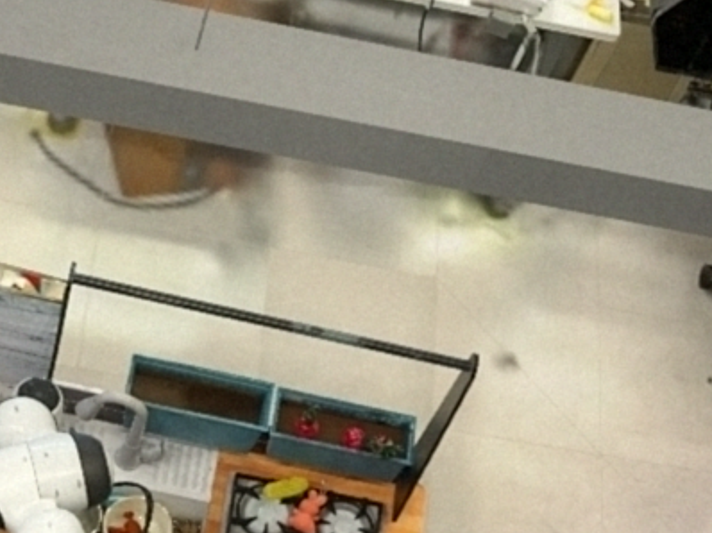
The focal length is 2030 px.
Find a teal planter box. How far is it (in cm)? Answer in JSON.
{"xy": [195, 401], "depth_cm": 363.4}
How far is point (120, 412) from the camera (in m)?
3.678
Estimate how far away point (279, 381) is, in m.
4.519
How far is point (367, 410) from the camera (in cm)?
366.1
